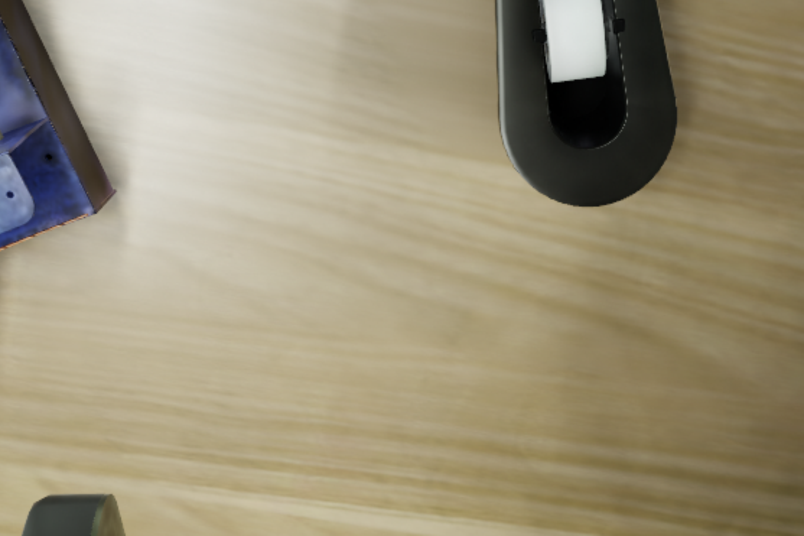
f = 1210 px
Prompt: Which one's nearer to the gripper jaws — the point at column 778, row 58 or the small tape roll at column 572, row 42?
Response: the small tape roll at column 572, row 42

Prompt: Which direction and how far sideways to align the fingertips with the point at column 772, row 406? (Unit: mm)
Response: right 150 millimeters

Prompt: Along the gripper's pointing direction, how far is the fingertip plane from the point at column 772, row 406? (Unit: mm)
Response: 281 millimeters

